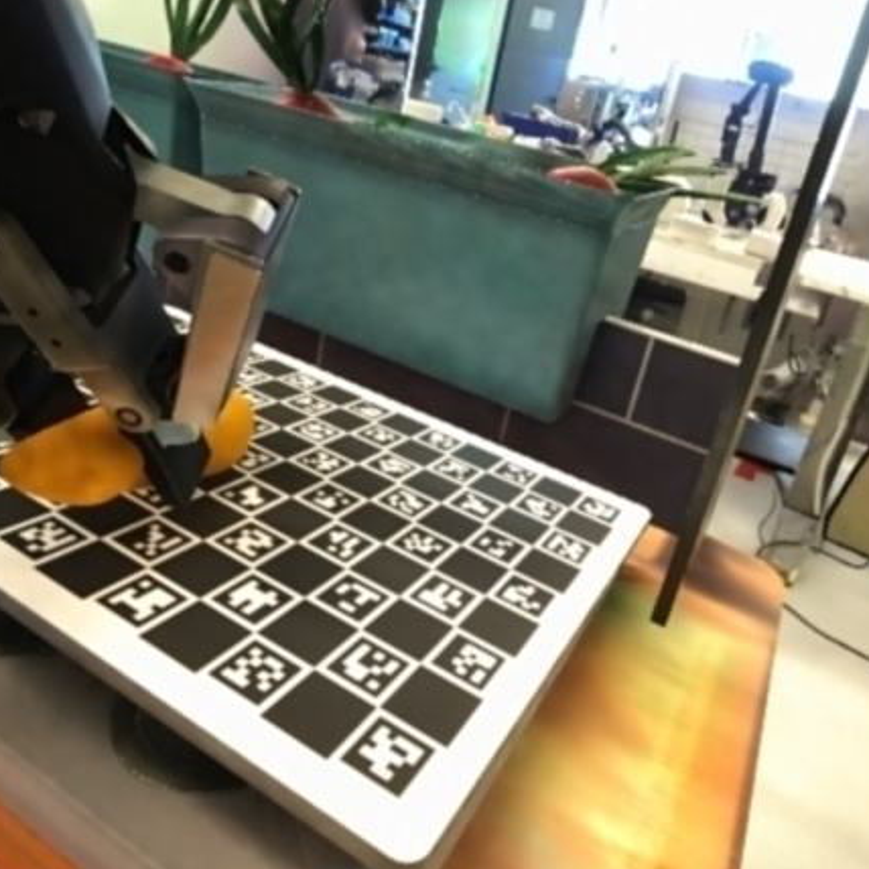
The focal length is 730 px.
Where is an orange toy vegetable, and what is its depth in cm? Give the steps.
Position in the image: (74, 474)
Edges: (57, 424), (84, 505)
Span in pixels = √((84 - 57)² + (505 - 424)²) = 85 px
True span ≈ 2.2 cm
Depth = focal length × true span / span in pixels = 730 × 2.2 / 85 = 18.9 cm
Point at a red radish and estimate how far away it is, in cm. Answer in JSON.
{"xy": [281, 25], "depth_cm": 36.8}
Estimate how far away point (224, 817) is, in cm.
17.9
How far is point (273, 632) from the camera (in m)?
0.20
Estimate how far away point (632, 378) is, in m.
0.38
